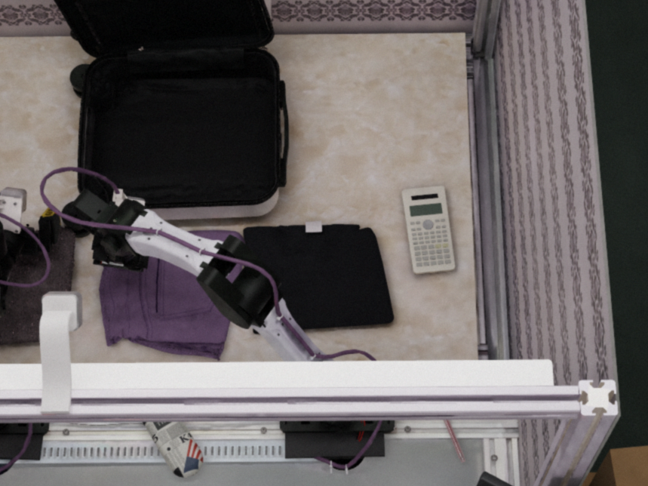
**I need to know if the spot at x=57, y=102 is closer than 100 centimeters to the camera. (yes/no)**
no

**I need to know if the spot at x=78, y=421 is closer than 70 centimeters to the camera. (yes/no)**
no

**I need to know if the white calculator at x=424, y=232 is closer than 510 centimeters to the camera. (yes/no)**
yes

